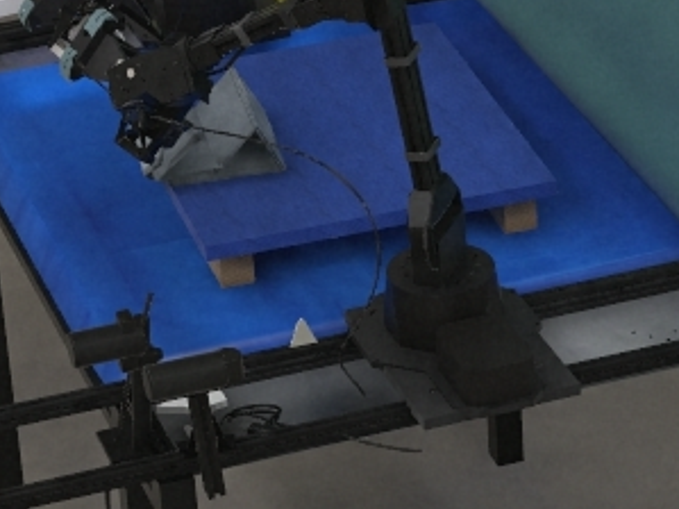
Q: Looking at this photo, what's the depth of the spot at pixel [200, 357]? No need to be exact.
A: About 13 ft.
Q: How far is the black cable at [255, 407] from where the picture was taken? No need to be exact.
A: About 14 ft.
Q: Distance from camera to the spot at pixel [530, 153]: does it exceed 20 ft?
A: No.
